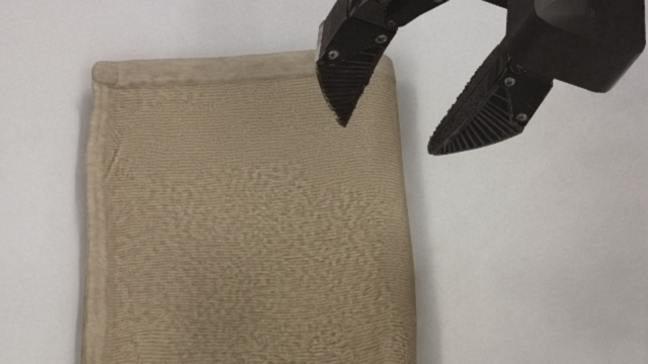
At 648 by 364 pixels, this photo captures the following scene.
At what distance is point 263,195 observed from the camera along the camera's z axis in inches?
43.86

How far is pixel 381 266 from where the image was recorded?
1073mm

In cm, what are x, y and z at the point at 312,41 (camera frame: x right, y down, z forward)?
(-0.7, -7.9, 119.7)

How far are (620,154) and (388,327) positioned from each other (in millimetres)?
182

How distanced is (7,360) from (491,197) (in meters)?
0.27

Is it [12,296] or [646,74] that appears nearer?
[12,296]

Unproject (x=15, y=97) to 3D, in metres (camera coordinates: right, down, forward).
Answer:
(-0.170, -0.047, 1.174)

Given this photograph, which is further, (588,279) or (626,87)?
(626,87)

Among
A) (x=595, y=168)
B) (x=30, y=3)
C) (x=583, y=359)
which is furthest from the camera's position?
(x=30, y=3)

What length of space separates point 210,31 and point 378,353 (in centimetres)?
25.4

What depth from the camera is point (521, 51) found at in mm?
829

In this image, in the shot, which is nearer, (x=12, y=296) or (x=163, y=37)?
(x=12, y=296)

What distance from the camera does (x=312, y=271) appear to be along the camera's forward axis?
3.549 feet

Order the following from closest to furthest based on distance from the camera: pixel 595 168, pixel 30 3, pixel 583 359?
pixel 583 359 < pixel 595 168 < pixel 30 3

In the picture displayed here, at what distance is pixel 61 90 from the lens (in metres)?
1.18

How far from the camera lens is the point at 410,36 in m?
1.20

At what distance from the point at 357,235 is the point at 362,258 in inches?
0.61

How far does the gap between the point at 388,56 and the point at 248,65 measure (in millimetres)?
83

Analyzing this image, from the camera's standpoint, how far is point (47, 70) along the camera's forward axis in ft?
3.89

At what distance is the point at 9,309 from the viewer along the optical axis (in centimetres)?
108.2

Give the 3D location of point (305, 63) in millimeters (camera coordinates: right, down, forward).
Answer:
(-10, -65, 1156)

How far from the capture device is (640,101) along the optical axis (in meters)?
1.17

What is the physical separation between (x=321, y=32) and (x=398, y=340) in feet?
0.51
